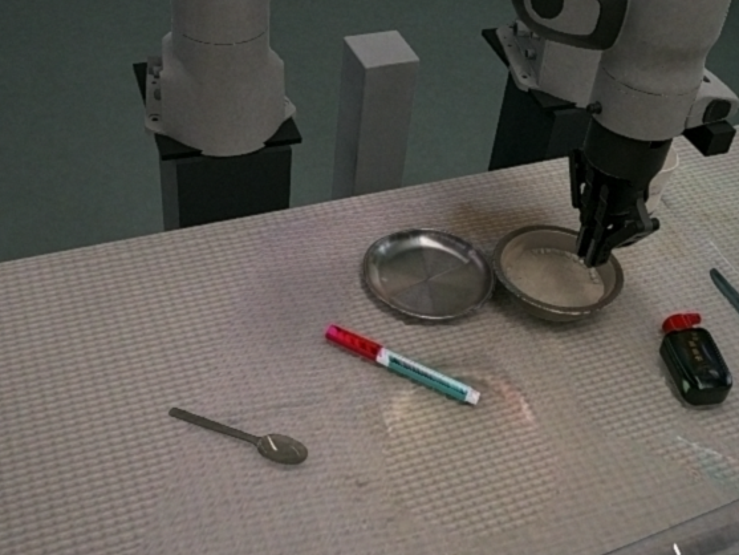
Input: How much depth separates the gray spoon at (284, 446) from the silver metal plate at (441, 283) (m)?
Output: 0.172 metres
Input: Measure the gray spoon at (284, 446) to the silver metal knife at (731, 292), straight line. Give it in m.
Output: 0.524 metres
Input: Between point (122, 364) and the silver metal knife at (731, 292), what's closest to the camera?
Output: Point (122, 364)
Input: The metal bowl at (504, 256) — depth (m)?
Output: 1.040 metres
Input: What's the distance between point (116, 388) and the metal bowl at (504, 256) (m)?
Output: 0.417 metres
